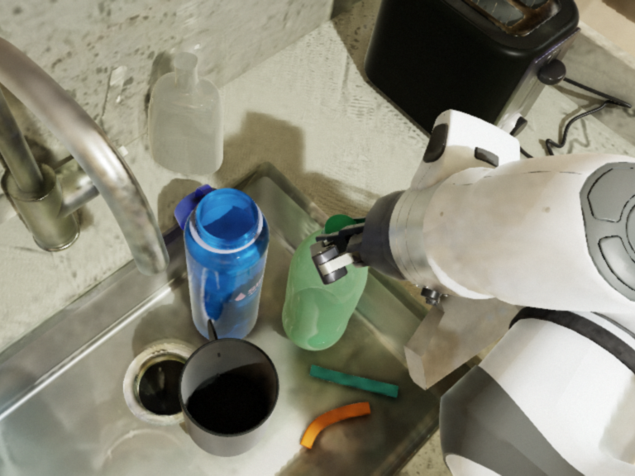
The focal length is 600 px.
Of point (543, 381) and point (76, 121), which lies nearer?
point (543, 381)

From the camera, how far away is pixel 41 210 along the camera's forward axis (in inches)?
24.56

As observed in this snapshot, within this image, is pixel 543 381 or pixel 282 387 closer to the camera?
pixel 543 381

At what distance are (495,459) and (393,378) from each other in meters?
0.532

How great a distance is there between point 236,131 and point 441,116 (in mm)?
433

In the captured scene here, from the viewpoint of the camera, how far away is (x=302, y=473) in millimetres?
767

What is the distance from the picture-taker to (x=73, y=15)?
1.889 feet

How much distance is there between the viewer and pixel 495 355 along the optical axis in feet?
1.185

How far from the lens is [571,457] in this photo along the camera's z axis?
0.301 m

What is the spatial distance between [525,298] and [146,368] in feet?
2.035

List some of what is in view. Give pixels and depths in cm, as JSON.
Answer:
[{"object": "orange curved strip", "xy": [336, 416], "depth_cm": 79.9}, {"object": "black cylindrical container", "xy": [237, 386], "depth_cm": 76.2}, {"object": "clear bottle", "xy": [187, 105], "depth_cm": 66.3}, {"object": "blue water bottle", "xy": [217, 272], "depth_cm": 62.9}, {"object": "faucet", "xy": [41, 211], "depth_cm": 62.5}, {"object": "teal strip", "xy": [378, 386], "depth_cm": 82.7}]

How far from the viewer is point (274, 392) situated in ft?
2.140

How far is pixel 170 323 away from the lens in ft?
2.745

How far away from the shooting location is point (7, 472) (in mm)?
720

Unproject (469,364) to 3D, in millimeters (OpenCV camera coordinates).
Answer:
(183, 152, 736)

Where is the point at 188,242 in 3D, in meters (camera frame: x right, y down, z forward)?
(-0.135, 0.005, 0.629)

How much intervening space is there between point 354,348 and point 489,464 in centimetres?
53.9
